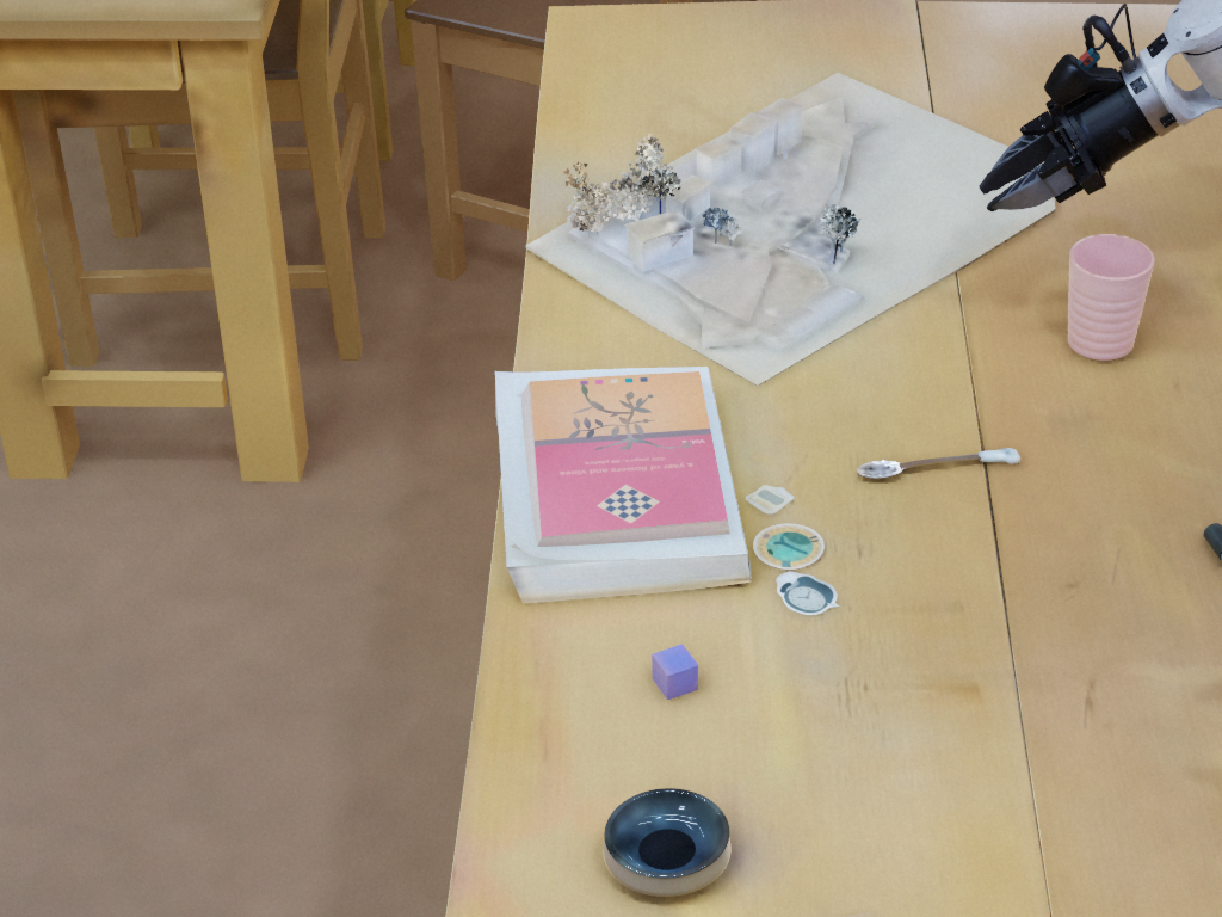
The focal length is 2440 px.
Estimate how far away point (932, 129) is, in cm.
273.0
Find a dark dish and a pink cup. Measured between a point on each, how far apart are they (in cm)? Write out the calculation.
Dark dish: at (653, 845), depth ~ 186.2 cm
Pink cup: at (1110, 309), depth ~ 232.9 cm
Gap across the image ~ 62.4 cm
Depth gap = 232.9 - 186.2 = 46.7 cm
Total distance = sqrt(gap across the image**2 + depth gap**2) = sqrt(62.4**2 + 46.7**2) = 77.9 cm
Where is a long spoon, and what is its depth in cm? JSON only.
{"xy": [1006, 454], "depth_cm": 224.7}
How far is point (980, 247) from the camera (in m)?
2.536
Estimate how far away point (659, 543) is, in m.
2.115
